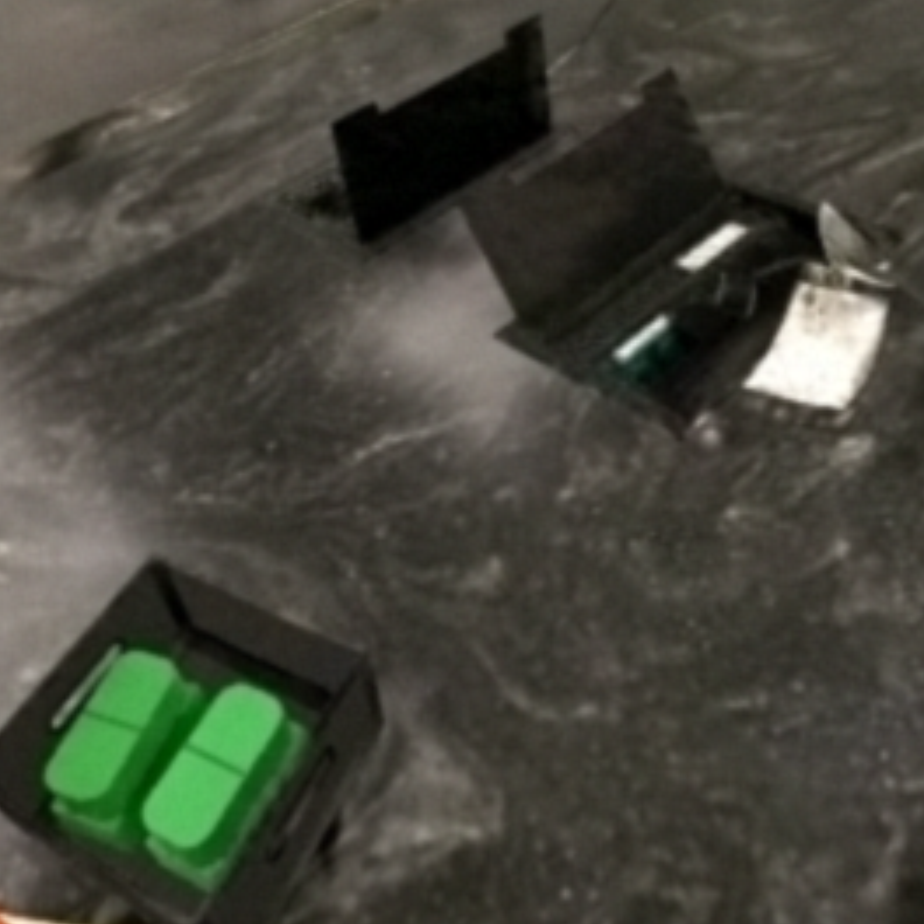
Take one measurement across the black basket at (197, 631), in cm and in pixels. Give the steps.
Physical span: about 12.1 cm
Opposite edges: (67, 653), (324, 831)
Apparent span = sqrt((324 - 67)^2 + (831 - 653)^2) = 313 px
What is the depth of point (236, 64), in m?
1.402
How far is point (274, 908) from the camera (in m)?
0.331
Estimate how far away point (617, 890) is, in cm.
32.5
